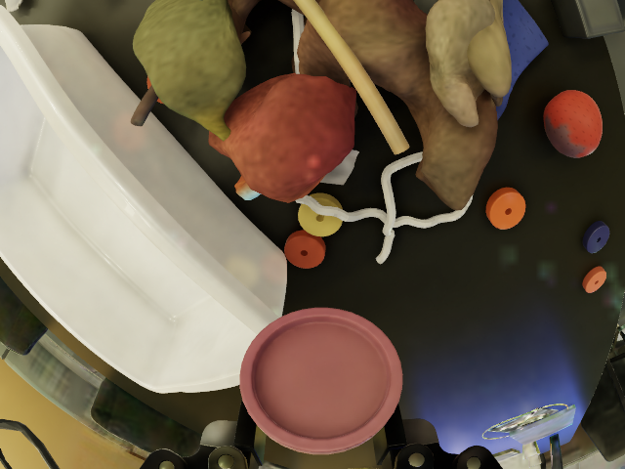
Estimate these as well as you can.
> how far away is the red ball seen at (x=571, y=139) from the camera in this shot
126 millimetres
> how about the spot at pixel (x=571, y=316), is it farther than 560 millimetres from the camera
Yes or no?
No
> Tell me how far into the scene the blue disc seen at (x=597, y=229) sits, measured from the camera.
184 millimetres
> What's the as-the-crow-flies distance from the blue disc seen at (x=597, y=229) to the red ball seen at (x=571, y=139)?
139 millimetres
> Kindly provide the distance between the spot at pixel (x=47, y=261) and the thin wooden stick seen at (x=395, y=139).
379 millimetres
